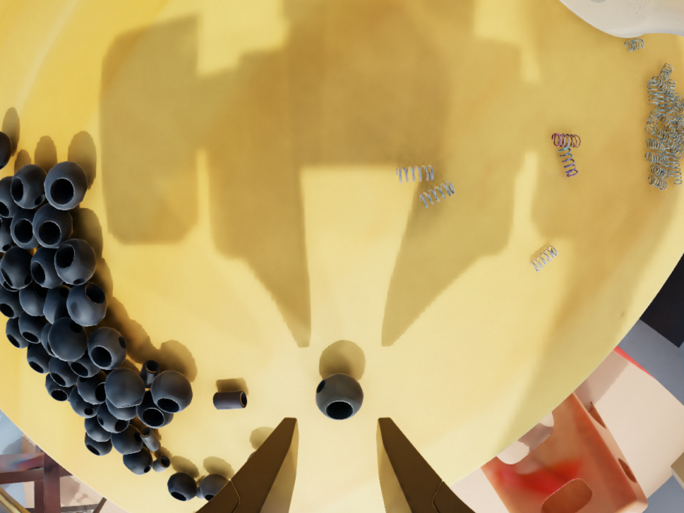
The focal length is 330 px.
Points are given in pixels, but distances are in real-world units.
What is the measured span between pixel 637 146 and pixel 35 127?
256 millimetres

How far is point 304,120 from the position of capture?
9.4 centimetres

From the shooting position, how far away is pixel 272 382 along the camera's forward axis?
0.123 m

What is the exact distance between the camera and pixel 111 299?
112 mm

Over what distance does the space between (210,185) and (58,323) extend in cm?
8.3

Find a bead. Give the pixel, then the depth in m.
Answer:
[347, 400], 0.106 m

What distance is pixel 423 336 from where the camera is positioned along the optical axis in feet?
0.386

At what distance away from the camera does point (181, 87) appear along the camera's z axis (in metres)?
0.089

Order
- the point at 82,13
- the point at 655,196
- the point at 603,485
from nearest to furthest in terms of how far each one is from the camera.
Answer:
the point at 82,13, the point at 655,196, the point at 603,485

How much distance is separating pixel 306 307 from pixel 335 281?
1.4 centimetres

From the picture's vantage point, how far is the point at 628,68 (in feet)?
0.275

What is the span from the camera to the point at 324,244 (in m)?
0.106

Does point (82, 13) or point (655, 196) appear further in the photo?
point (655, 196)

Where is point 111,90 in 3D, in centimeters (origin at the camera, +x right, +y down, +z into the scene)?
(-8.3, -5.9, 8.7)

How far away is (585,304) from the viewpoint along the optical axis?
0.116 meters

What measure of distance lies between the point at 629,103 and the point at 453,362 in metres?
0.134

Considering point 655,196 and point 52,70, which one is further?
point 655,196

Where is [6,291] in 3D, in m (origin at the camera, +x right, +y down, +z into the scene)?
(-0.157, 0.017, 0.096)
